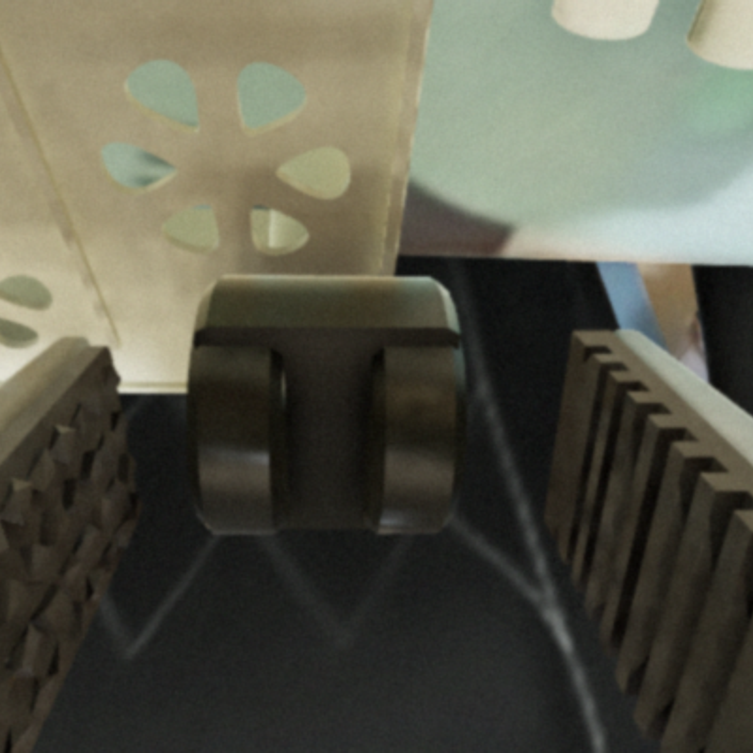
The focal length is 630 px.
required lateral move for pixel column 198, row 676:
left
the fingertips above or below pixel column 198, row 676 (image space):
above
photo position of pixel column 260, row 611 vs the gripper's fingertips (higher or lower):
lower
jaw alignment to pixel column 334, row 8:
0.2 centimeters to the left, then 4.2 centimeters up
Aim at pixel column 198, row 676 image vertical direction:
down
